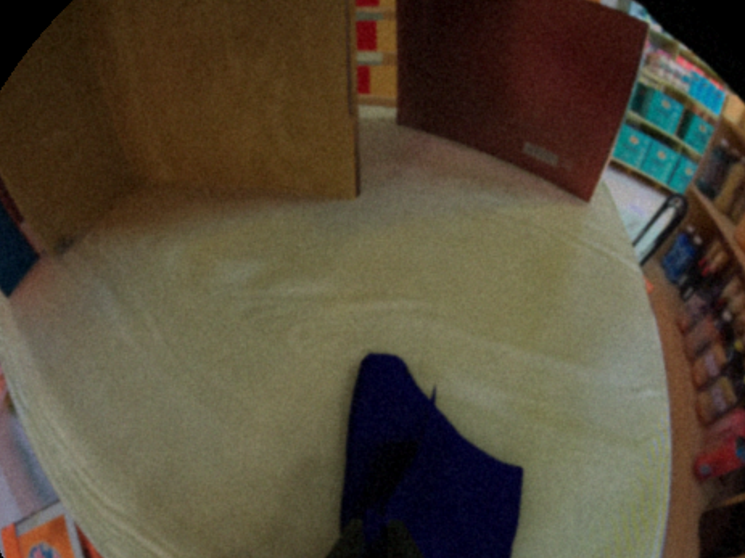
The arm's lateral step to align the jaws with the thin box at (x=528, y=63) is 167 millimeters to the right.
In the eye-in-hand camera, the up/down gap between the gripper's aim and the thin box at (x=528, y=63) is 325 millimeters up.
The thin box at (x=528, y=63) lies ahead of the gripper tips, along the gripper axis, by 200 millimeters.
